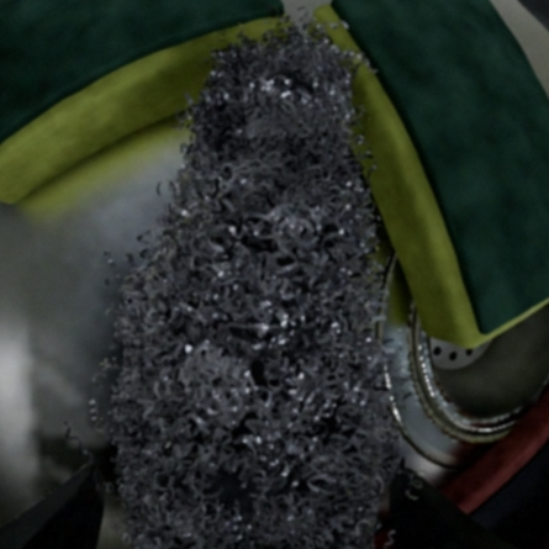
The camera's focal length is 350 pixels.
(1) Is pixel [37, 533] in excess of 4 in from the lens?
Solution: Nope
(2) Is pixel [80, 294] in excess of 9 in from the lens?
Solution: Nope
(3) Is the steel wool scrubber near [264, 512] in excess of 1 in from the lens?
Solution: Yep
(4) Is pixel [462, 162] in excess of 6 in from the lens?
Solution: Nope
(5) Is pixel [468, 59] in excess of 1.4 in from the lens?
Solution: Yep
(6) Is pixel [423, 296] in excess of 7 in from the lens?
Solution: Nope
(7) Between pixel [423, 296] and the steel wool scrubber near [264, 512], what's the distance, in inches? Tell me briefly.
Solution: Best guess: 2.7 in.
(8) Work out how far pixel [91, 122] is from the camera's viewpoint. (in inches) Tell me briefly.
Solution: It's 2.9 in away.
